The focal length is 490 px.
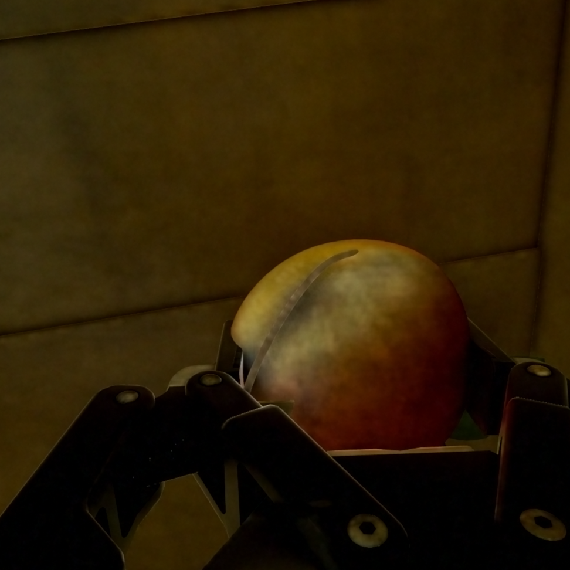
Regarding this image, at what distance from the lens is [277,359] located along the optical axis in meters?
0.126

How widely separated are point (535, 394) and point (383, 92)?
0.119 metres

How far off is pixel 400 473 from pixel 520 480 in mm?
20

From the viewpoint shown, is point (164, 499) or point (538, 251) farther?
point (164, 499)

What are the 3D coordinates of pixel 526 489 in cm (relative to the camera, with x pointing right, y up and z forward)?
(3.7, -3.2, 7.5)

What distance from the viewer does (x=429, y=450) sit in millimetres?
96

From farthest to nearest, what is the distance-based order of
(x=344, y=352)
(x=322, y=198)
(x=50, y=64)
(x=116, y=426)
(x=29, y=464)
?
1. (x=29, y=464)
2. (x=322, y=198)
3. (x=50, y=64)
4. (x=344, y=352)
5. (x=116, y=426)

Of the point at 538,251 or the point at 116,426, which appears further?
the point at 538,251

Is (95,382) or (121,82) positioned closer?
(121,82)

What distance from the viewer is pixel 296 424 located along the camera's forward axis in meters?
0.092

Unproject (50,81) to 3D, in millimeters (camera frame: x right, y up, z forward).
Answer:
(-78, 68, 165)

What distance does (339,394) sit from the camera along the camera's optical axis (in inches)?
4.83

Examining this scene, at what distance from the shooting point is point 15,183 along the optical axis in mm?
177

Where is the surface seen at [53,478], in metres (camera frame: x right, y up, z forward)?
(-0.040, -0.033, 0.084)

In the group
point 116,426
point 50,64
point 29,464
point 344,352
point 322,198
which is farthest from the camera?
point 29,464

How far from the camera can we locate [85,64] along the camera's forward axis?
0.164 m

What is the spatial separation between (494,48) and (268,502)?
0.567 ft

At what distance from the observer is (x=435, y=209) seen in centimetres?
20.1

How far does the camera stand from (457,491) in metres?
0.083

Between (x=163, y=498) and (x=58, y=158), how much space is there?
0.552 ft

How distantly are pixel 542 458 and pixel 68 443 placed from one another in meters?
0.085

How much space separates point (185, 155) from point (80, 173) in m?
0.038

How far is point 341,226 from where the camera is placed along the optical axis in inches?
7.82
